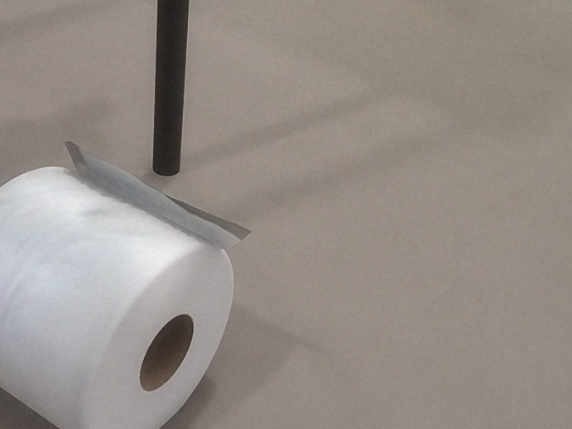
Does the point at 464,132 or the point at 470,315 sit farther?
the point at 464,132

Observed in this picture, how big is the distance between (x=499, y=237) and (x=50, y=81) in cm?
42.1

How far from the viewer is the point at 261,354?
0.475m

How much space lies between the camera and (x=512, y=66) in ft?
2.925

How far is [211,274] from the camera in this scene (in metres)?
0.398

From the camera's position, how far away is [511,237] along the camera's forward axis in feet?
2.015

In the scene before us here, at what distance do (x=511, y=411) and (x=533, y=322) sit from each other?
88mm

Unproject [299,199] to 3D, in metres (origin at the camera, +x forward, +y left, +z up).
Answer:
(0.620, -0.010, 0.012)

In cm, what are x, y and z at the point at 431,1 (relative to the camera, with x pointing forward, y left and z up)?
(103.6, -18.6, 27.2)

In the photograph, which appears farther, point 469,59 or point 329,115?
point 469,59

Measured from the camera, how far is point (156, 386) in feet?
1.307

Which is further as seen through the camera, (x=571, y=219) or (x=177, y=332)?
(x=571, y=219)

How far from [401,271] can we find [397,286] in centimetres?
1.8

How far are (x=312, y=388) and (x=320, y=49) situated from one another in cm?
49.5

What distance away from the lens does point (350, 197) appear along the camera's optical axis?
63.1 cm

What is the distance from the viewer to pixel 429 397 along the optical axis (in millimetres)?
464

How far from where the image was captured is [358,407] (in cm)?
45.1
